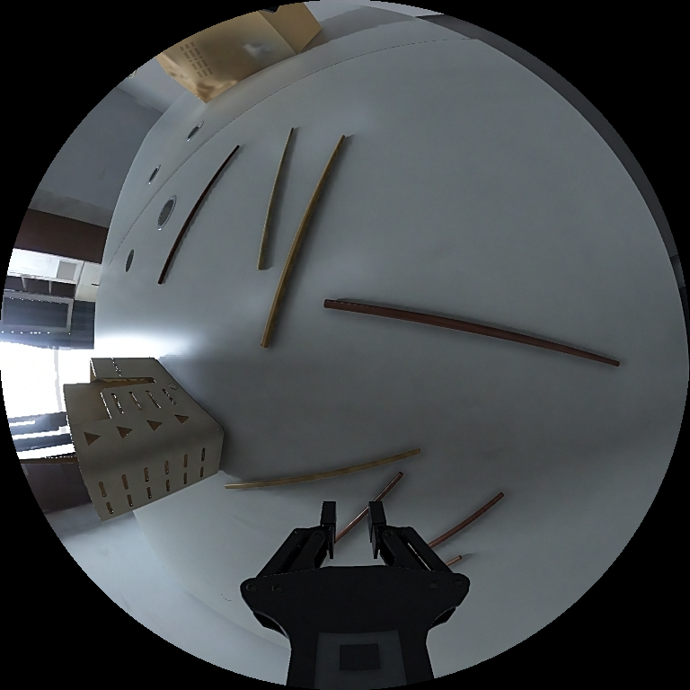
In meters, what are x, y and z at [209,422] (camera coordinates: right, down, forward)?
(-0.146, 0.084, 0.220)

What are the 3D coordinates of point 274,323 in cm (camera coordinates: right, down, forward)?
(-6.2, -1.9, 20.3)

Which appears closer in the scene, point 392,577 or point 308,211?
point 392,577

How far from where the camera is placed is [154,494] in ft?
0.47

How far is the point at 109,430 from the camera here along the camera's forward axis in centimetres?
12.4

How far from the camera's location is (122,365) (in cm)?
22.2

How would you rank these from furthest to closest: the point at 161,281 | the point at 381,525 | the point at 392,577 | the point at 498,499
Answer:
1. the point at 161,281
2. the point at 498,499
3. the point at 381,525
4. the point at 392,577

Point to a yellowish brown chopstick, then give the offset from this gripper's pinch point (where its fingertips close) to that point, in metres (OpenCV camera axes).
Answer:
(319, 474), offset (-0.026, 0.009, 0.061)

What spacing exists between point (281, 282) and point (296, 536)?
0.608ft

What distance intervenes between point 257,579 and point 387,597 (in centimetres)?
5.1

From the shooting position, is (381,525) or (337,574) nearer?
(337,574)

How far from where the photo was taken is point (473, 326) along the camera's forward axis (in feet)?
0.46

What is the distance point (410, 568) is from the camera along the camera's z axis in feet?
0.22

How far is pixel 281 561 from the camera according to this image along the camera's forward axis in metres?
0.07

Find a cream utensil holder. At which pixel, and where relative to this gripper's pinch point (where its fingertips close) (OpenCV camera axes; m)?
[135,437], offset (-0.187, -0.021, 0.018)

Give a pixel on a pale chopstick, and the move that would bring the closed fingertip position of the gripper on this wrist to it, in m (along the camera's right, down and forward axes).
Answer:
(260,251), offset (-0.086, -0.192, 0.087)

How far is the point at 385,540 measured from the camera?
0.09m

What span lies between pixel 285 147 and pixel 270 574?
14.20 inches

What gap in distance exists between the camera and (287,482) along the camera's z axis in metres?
0.19

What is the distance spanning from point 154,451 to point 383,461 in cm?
19.3
